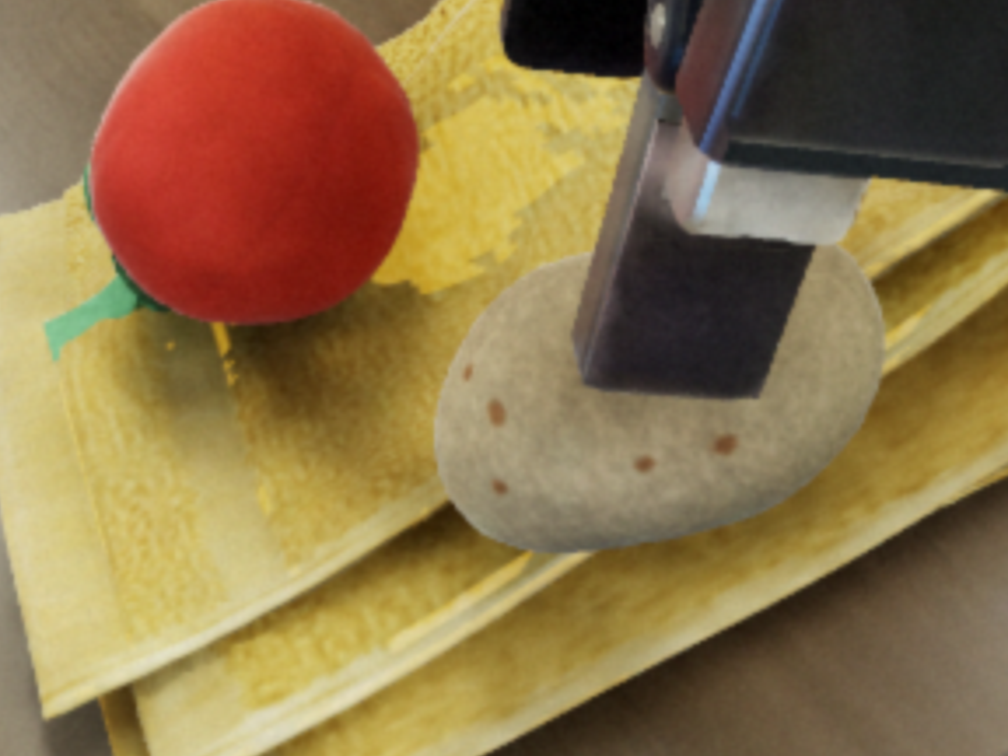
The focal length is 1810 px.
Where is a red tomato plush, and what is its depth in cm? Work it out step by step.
Pixel: (264, 113)
Opposite edges: (84, 186), (415, 131)
Span in the image = sqrt((415 - 84)**2 + (186 - 131)**2) = 336 px
Actual span ~ 5.3 cm
Distance = focal length * actual span / span in the image = 1810 * 5.3 / 336 = 28.6 cm
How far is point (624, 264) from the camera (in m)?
0.189
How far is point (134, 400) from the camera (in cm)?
30.9
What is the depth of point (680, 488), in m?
0.234
